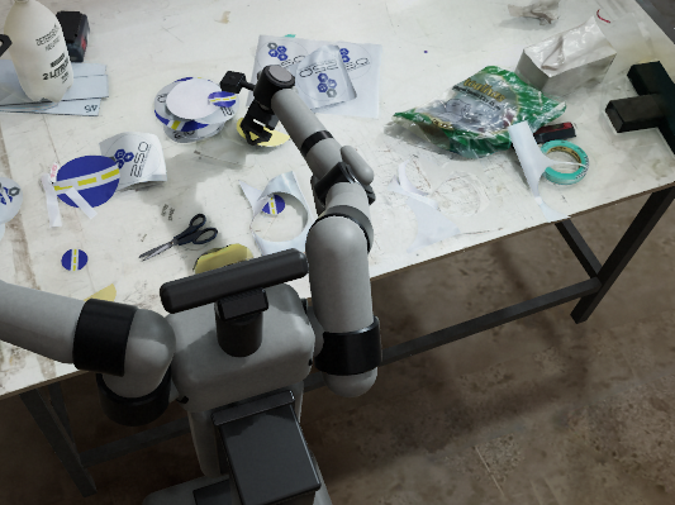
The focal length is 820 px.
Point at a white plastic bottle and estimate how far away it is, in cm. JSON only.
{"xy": [42, 55], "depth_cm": 167.3}
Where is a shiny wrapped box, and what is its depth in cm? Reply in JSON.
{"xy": [548, 75], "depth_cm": 177.8}
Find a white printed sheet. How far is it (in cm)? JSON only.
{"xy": [137, 156], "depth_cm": 171.4}
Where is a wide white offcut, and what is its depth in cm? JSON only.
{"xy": [432, 232], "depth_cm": 164.0}
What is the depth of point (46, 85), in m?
1.742
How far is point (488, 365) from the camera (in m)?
2.524
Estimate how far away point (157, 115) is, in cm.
180.2
